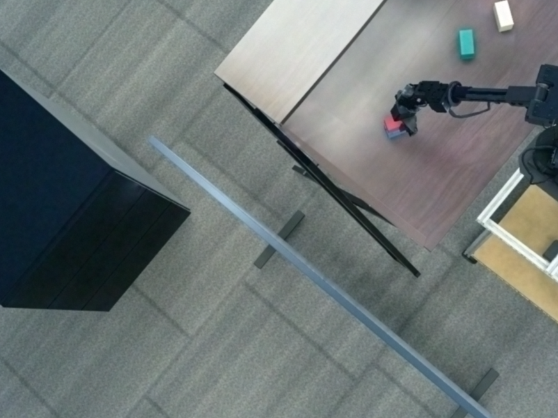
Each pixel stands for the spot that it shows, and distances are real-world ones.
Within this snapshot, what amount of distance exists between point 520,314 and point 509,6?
1.00m

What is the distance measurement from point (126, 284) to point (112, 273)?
0.17 metres

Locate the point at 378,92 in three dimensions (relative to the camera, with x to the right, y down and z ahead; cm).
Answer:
(23.3, -27.3, 167.6)

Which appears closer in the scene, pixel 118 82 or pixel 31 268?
pixel 31 268

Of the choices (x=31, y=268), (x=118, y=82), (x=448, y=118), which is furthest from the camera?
(x=118, y=82)

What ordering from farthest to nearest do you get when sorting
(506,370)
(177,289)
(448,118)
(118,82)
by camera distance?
(118,82), (177,289), (506,370), (448,118)

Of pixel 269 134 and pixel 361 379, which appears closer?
pixel 361 379

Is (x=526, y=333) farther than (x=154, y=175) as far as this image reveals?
No

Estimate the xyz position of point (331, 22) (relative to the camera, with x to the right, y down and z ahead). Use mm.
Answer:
(116, -416, 1587)

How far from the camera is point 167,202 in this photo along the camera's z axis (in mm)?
2195

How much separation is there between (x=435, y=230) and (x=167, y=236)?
1.08m

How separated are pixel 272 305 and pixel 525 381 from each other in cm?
81.2

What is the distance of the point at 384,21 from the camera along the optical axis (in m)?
1.70

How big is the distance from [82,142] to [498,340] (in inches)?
54.28

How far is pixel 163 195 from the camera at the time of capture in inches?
85.58

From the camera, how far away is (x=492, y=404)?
7.241 feet

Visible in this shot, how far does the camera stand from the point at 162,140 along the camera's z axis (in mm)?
2517

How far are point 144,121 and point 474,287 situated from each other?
1.26m

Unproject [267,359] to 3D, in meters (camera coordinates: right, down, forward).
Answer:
(-0.039, 0.491, 2.339)

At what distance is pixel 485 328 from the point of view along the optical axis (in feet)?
7.36

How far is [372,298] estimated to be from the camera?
2.31 m

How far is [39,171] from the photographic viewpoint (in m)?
1.81

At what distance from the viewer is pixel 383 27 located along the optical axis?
1.70m
